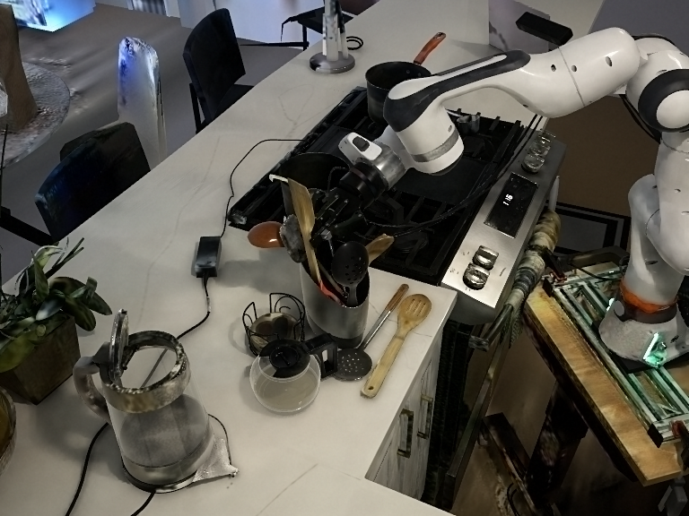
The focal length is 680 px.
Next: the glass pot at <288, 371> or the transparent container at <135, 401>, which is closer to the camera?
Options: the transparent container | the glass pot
the transparent container

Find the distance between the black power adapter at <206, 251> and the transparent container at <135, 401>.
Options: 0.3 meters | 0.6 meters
0.6 meters

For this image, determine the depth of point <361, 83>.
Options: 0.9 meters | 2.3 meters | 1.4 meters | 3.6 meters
2.3 meters

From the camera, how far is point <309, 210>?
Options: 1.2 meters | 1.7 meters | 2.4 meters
1.2 meters

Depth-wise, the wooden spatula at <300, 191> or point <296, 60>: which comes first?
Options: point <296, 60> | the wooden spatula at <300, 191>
the wooden spatula at <300, 191>

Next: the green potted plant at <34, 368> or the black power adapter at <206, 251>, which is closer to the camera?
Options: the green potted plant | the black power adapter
the green potted plant

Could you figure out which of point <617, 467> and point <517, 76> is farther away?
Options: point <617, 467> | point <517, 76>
point <617, 467>

